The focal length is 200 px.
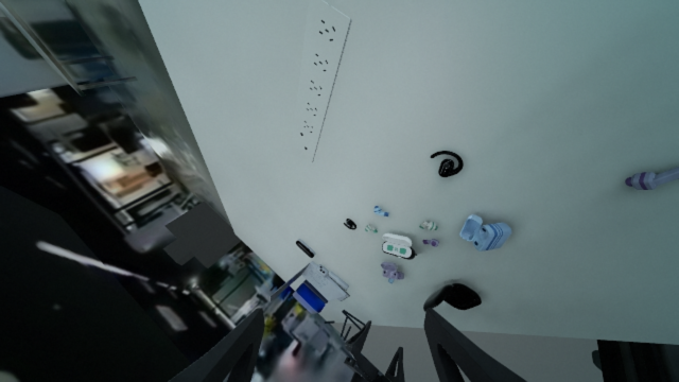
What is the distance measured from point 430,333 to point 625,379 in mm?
714

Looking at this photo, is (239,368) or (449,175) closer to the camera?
(239,368)

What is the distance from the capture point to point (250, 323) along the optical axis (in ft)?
0.307

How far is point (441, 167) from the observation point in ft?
0.927

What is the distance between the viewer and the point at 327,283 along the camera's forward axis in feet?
3.111

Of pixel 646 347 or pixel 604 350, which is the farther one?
pixel 604 350

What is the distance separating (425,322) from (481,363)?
0.040m

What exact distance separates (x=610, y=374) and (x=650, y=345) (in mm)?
98

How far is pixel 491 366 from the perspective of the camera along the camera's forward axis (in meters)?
0.068

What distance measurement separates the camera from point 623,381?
41.8 cm

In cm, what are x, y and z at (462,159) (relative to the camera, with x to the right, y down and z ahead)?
(16.4, -4.2, 26.6)

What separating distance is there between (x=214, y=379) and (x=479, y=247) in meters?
0.345

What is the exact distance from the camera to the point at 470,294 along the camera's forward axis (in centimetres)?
39.7

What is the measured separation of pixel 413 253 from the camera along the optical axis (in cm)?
41.0

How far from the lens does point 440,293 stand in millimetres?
392

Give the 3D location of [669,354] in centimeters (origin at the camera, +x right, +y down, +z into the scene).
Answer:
(66.8, 33.1, 40.1)

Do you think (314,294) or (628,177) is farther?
(314,294)
